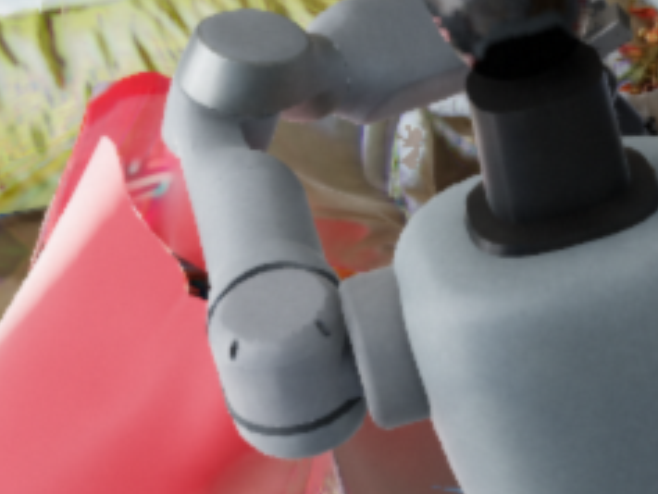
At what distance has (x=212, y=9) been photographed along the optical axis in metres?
3.767

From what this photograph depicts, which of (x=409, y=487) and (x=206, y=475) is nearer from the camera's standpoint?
(x=206, y=475)

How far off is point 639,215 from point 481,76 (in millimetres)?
144

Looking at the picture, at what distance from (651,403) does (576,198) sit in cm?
15.1

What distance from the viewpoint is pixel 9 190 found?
388.6cm

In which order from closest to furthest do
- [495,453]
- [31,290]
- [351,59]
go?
[495,453] < [351,59] < [31,290]

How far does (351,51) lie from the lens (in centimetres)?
255.6

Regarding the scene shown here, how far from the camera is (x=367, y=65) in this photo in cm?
256.1

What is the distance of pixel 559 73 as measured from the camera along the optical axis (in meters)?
2.093

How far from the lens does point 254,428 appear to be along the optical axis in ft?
7.217

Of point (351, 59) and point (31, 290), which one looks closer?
point (351, 59)

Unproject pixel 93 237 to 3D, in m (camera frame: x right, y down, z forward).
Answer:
(-0.206, -0.008, 2.689)

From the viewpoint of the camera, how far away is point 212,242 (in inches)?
90.61

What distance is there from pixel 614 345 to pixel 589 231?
0.263 feet

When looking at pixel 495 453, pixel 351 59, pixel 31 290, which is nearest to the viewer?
pixel 495 453

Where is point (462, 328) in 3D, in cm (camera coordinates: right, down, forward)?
(9.0, 5.6, 209.1)

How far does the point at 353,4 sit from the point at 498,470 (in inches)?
22.59

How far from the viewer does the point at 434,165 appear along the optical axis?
2977 mm

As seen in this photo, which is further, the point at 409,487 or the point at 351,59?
the point at 409,487

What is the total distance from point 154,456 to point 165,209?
1.327 feet

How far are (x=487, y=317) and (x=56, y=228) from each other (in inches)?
30.61

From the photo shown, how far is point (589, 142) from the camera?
2.087 m

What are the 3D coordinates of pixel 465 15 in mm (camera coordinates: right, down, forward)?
(90, -153, 2036)
